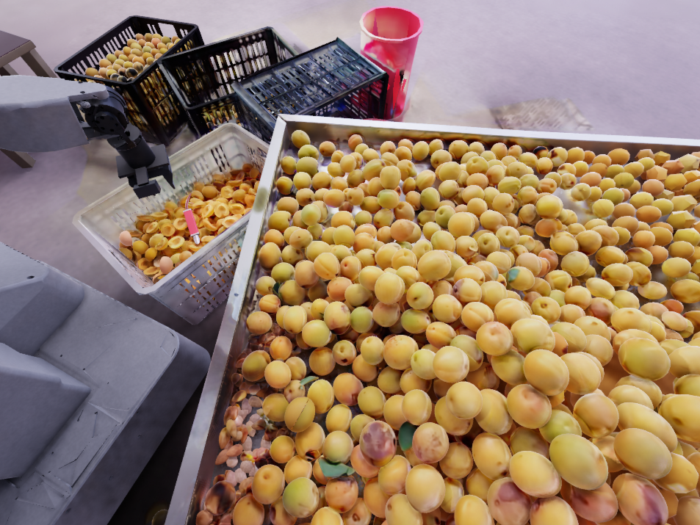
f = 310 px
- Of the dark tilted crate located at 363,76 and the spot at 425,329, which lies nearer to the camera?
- The spot at 425,329.
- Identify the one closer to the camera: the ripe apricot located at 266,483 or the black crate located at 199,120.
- The ripe apricot.
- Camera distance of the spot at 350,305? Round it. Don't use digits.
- Twenty-one inches.
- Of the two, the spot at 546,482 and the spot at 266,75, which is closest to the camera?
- The spot at 546,482.
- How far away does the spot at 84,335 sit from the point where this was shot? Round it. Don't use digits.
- Twenty-seven inches.
